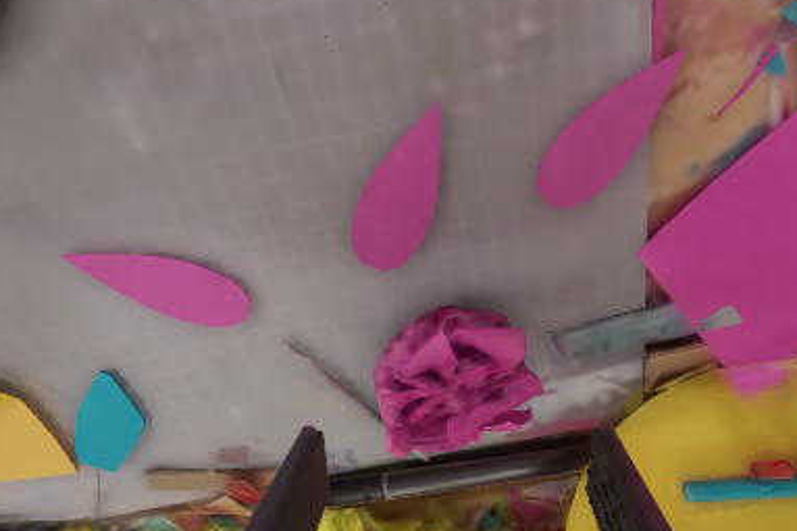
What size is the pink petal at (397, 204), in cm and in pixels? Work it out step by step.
Real size ~ 5.9 cm
Endpoints: (367, 266), (438, 123)
Size in pixels = sqrt((438 - 367)**2 + (266 - 123)**2) = 160 px
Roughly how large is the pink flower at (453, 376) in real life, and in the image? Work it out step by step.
Real size ~ 5.9 cm
Endpoints: (376, 391), (525, 364)
Size in pixels = sqrt((525 - 376)**2 + (391 - 364)**2) = 151 px
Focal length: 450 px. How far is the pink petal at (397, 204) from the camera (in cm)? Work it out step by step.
Distance from the camera = focal length * real size / size in pixels = 450 * 5.9 / 160 = 16.6 cm
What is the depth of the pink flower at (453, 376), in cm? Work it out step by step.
Distance from the camera = focal length * real size / size in pixels = 450 * 5.9 / 151 = 17.6 cm
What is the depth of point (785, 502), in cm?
17.6
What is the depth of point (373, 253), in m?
0.17
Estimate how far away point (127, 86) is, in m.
0.14
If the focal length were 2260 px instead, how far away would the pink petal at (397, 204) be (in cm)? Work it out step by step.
Distance from the camera = focal length * real size / size in pixels = 2260 * 5.9 / 160 = 83.3 cm
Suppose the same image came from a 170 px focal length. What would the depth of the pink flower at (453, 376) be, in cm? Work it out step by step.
Distance from the camera = focal length * real size / size in pixels = 170 * 5.9 / 151 = 6.6 cm
